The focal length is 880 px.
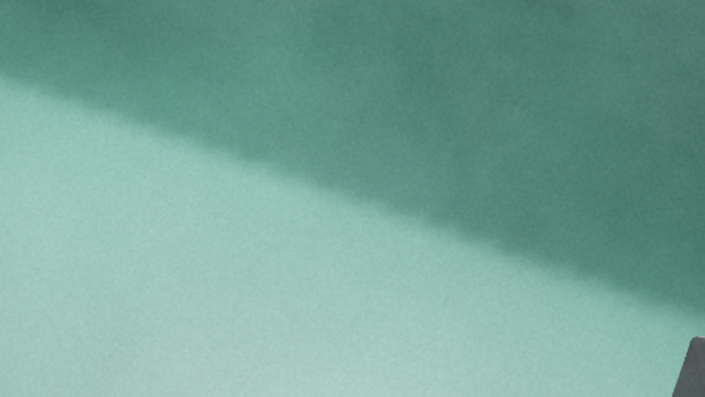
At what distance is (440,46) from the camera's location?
0.767 meters

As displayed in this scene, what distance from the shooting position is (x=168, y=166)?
742mm

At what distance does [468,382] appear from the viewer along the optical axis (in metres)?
0.651

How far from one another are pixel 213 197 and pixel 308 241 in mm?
91

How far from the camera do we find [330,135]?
741 mm

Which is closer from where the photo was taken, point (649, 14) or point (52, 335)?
point (52, 335)

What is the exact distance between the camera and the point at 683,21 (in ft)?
2.481

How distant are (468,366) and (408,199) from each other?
13.9 cm

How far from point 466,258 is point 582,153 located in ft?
0.421

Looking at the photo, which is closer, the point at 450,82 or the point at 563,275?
the point at 563,275

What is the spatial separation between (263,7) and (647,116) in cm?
34.6

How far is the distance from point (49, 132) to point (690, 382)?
2.393 feet

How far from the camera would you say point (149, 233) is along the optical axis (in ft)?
2.356

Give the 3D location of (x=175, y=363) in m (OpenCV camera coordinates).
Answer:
(-0.136, 0.126, 0.673)

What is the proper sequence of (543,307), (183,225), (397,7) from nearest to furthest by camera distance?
1. (543,307)
2. (183,225)
3. (397,7)

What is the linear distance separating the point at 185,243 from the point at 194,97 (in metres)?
0.137

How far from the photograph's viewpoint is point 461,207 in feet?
2.313

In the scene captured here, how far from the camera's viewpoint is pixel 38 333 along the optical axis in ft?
2.267

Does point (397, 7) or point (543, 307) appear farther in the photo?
point (397, 7)

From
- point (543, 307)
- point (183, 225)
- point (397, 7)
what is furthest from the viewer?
point (397, 7)

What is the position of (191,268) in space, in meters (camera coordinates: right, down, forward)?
(-0.130, 0.056, 0.703)

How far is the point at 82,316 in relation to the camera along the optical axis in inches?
27.32

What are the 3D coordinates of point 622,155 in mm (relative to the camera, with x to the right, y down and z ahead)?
(213, -35, 712)
